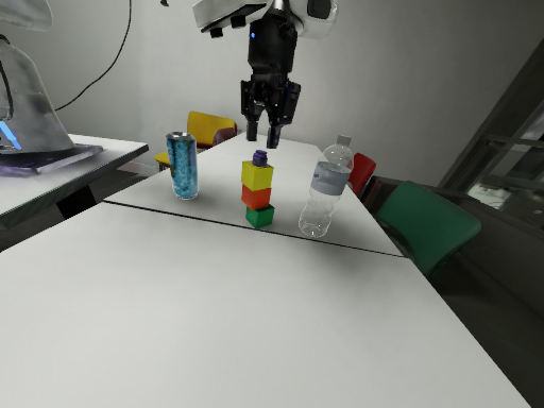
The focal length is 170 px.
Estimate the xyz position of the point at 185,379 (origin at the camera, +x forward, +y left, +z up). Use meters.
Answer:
(0.174, 0.090, -0.184)

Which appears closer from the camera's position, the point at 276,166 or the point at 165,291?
the point at 165,291

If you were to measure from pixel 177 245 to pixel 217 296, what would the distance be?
0.135m

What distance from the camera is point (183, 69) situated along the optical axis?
5.118 ft

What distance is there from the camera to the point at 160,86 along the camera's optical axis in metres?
1.642

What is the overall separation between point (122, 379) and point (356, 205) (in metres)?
0.664

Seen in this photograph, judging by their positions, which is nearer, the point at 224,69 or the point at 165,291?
the point at 165,291

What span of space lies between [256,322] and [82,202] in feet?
2.447

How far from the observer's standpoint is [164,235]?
0.338 metres

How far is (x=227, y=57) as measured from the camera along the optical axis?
1.491 metres

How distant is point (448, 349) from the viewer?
0.792 feet

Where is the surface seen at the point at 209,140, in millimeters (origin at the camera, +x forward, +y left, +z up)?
(1641, 614, 624)

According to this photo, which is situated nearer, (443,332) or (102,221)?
(443,332)

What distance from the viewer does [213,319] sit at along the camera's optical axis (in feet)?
0.738

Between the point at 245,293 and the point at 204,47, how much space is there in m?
2.023

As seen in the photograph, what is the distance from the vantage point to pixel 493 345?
595 mm

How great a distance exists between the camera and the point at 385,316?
0.268 m

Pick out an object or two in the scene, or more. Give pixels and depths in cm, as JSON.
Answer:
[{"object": "blue can", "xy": [177, 148], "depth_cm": 38.5}, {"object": "green chair", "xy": [447, 227], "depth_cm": 67.6}, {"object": "yellow block", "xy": [259, 174], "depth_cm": 34.0}, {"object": "green block", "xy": [259, 214], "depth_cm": 38.1}, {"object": "clear plastic bottle", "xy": [316, 214], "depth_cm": 38.1}]
